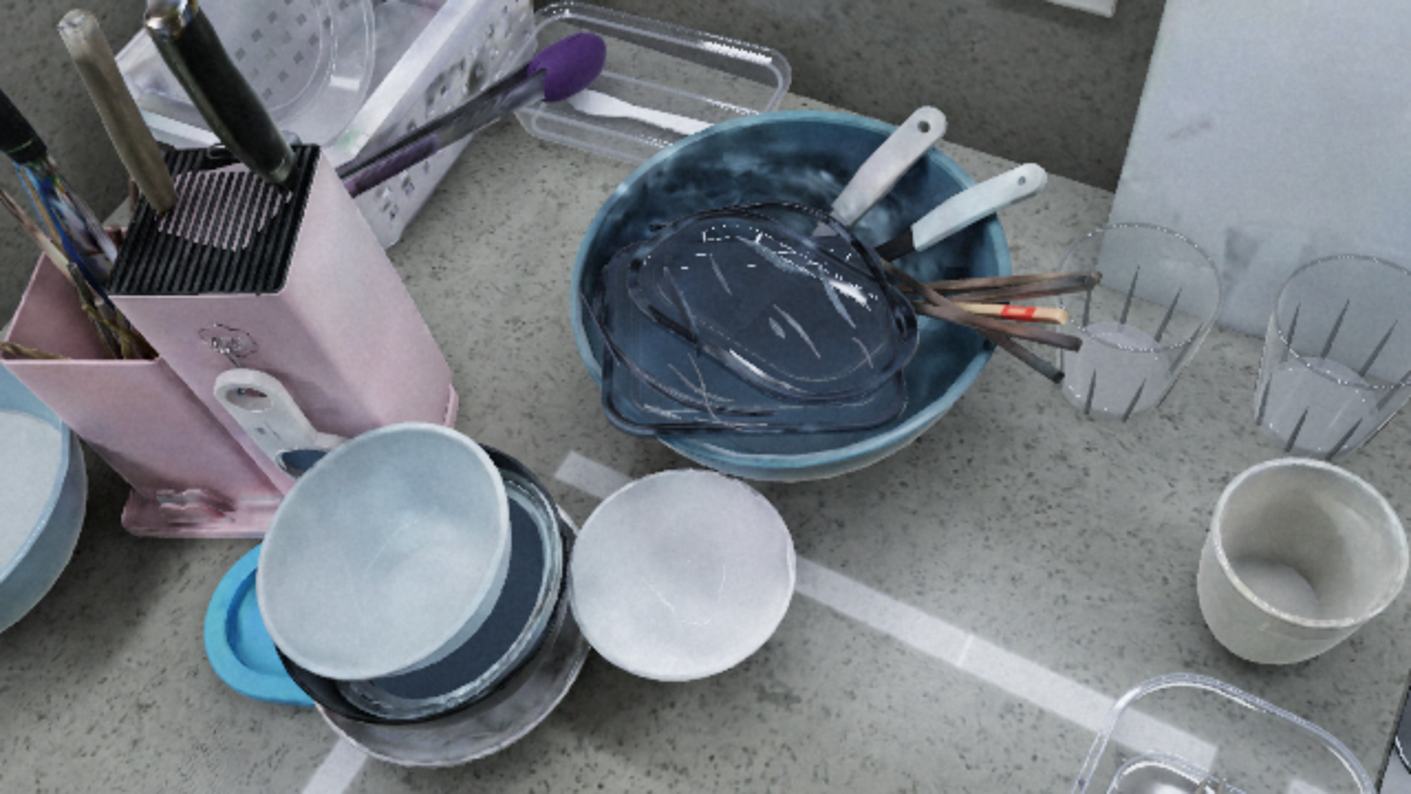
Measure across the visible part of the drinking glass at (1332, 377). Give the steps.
Real size ≈ 11.8 cm
Edges: (1332, 255), (1332, 458)
Size in pixels = 458 - 255 = 203 px
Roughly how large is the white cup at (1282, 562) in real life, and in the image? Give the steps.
Real size ≈ 10.9 cm
Edges: (1206, 622), (1376, 491)
Size in pixels = sqrt((1376 - 1206)^2 + (622 - 491)^2) = 215 px
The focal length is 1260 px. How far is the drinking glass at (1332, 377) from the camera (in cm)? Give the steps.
Depth = focal length * real size / size in pixels = 1260 * 11.8 / 203 = 73.2 cm
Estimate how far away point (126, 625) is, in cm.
79.1
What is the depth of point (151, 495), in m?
0.822
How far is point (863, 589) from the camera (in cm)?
74.3
